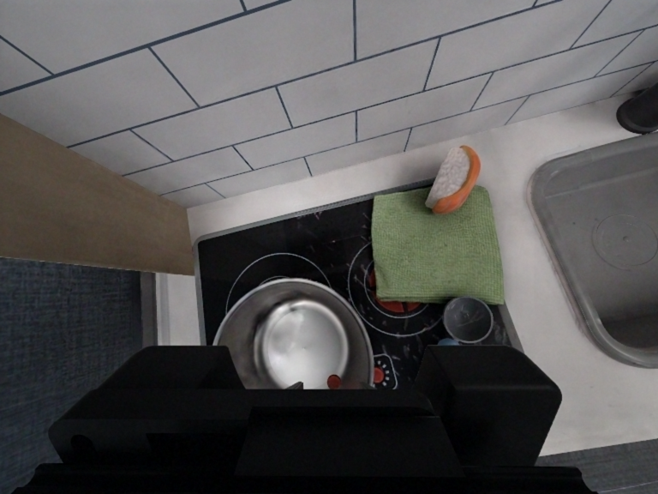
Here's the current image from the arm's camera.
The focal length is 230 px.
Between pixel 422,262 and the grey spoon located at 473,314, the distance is 5.8 cm.
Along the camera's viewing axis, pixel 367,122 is 18.8 cm out.
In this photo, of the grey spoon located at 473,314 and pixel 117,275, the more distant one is pixel 117,275.
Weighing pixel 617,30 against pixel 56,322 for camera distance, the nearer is pixel 617,30.
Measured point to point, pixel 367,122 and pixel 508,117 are 14.4 cm apart.
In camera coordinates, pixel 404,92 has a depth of 16.7 cm.
